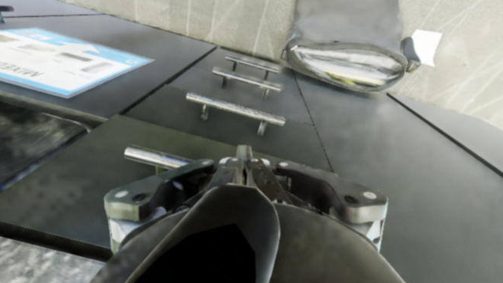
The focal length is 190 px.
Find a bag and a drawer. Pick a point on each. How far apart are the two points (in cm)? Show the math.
Bag: pixel (351, 21), depth ≈ 67.6 cm
Drawer: pixel (284, 108), depth ≈ 41.3 cm
Gap in the image plane ≈ 44.9 cm
Depth gap = 67.6 - 41.3 = 26.3 cm
Distance = √(gap in the image plane² + depth gap²) = √(44.9² + 26.3²) = 52.0 cm
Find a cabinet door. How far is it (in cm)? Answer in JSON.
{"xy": [475, 130], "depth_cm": 60.0}
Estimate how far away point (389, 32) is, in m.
0.695
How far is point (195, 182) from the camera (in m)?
0.108
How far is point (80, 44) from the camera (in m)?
0.427
